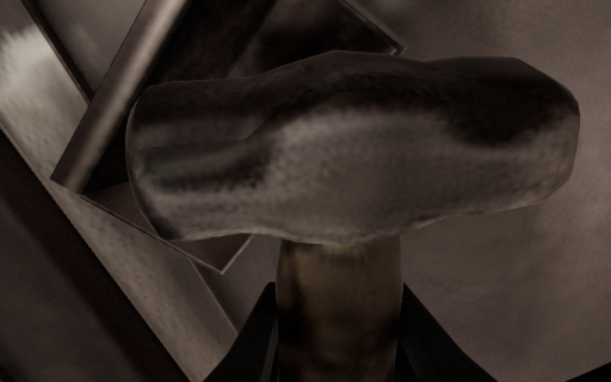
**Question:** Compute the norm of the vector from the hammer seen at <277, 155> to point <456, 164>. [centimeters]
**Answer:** 3.1 cm

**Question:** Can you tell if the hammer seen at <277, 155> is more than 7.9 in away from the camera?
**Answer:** No

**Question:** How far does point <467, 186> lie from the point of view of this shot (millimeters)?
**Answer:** 87 mm

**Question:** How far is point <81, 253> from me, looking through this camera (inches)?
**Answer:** 8.5 in

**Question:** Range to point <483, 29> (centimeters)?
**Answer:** 17.1 cm

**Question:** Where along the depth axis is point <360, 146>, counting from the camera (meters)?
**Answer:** 0.082 m

